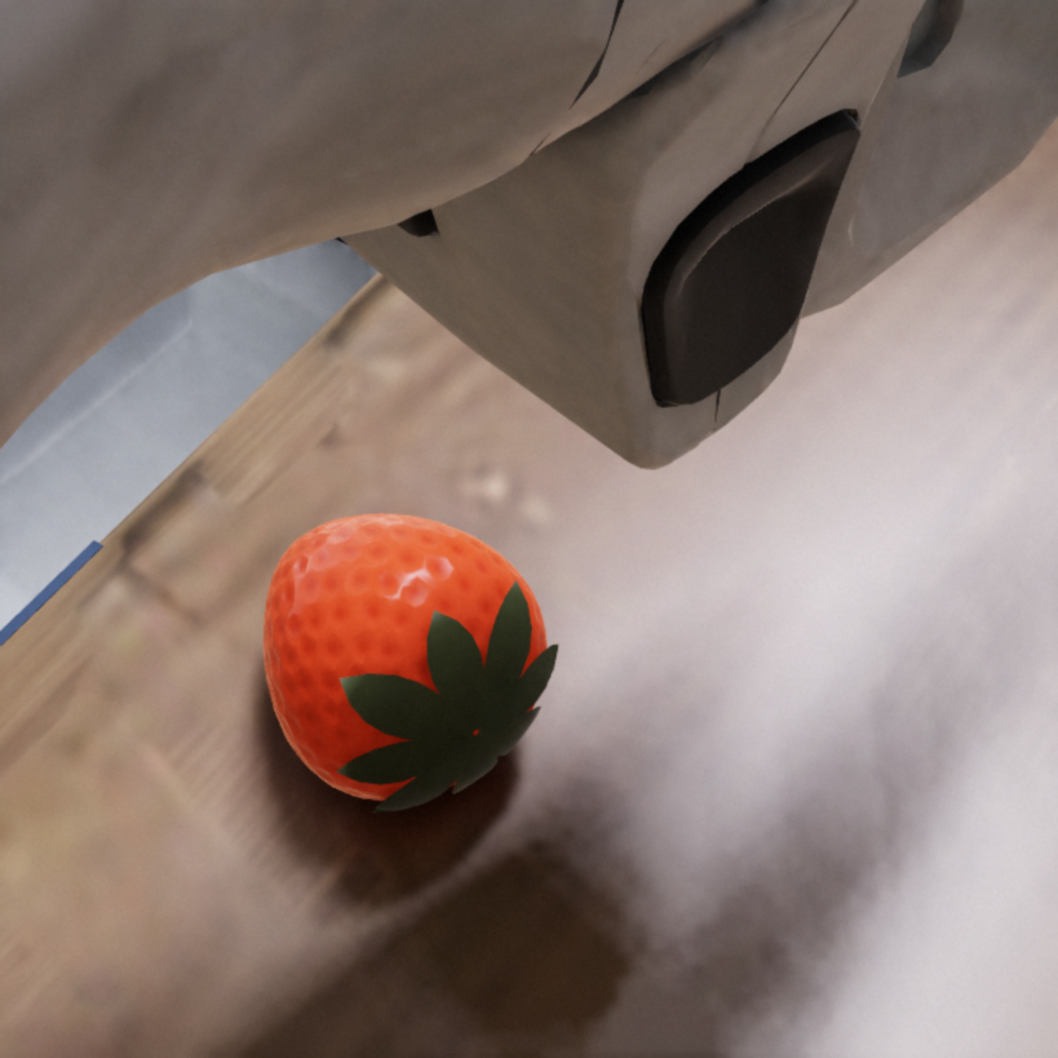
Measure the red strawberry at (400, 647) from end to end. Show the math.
Physical size ≈ 4.3 cm
Edge pixels: (336, 519), (469, 785)
Apparent size = sqrt((469 - 336)^2 + (785 - 519)^2) = 297 px
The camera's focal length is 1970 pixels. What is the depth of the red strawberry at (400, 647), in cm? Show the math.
Distance = focal length * physical size / apparent size = 1970 * 4.3 / 297 = 28.5 cm
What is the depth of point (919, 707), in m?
0.315
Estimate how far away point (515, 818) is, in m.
0.299
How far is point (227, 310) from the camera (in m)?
1.017
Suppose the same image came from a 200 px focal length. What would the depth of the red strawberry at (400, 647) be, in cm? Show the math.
Distance = focal length * physical size / apparent size = 200 * 4.3 / 297 = 2.9 cm
